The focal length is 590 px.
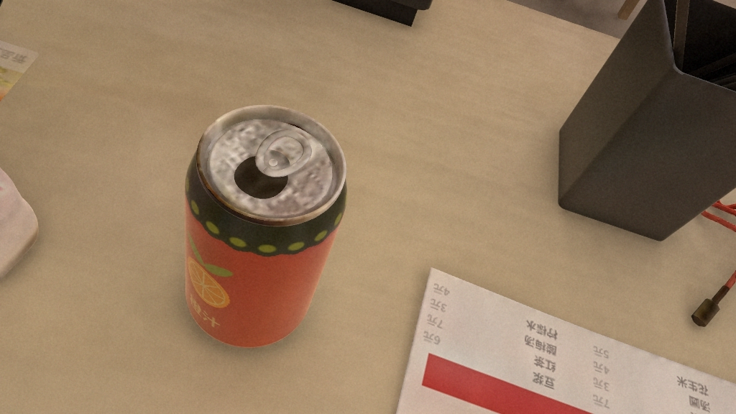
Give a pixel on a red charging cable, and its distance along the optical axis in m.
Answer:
(712, 305), 0.374 m

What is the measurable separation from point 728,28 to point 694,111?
0.297ft

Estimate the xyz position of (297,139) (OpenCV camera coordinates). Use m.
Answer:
(-0.028, -0.027, 0.231)

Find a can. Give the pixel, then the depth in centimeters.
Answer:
(275,233), 21.1 centimeters

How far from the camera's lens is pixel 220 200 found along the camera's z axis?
205 mm

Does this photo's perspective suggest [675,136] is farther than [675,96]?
Yes

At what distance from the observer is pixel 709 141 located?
331 millimetres

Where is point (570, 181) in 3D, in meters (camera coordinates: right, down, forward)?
(0.136, -0.017, 0.395)

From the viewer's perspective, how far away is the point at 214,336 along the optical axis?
284mm

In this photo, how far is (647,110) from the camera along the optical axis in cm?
32.4

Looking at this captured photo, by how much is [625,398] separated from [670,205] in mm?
128

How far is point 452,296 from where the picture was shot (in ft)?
1.104

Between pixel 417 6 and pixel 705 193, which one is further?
pixel 417 6

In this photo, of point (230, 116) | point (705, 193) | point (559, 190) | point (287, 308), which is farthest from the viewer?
point (559, 190)

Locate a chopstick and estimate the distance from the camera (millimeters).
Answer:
(721, 64), 375 millimeters

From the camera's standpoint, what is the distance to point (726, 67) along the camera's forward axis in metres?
0.386

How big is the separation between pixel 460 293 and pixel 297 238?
0.496 feet

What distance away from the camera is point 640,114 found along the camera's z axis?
12.92 inches

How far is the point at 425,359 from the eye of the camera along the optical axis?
312mm

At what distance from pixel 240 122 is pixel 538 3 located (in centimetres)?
194.9
